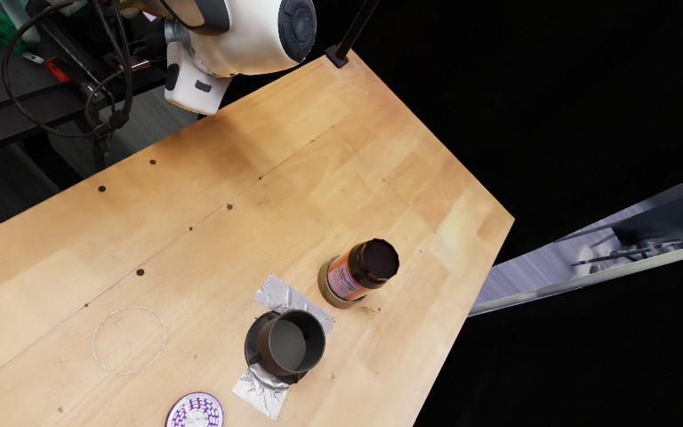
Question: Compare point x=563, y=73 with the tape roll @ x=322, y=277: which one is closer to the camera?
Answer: The tape roll @ x=322, y=277 is nearer.

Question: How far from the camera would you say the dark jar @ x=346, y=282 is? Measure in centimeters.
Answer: Roughly 55.2 centimeters.

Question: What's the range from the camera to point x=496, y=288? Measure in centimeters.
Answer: 202.4 centimeters from the camera.

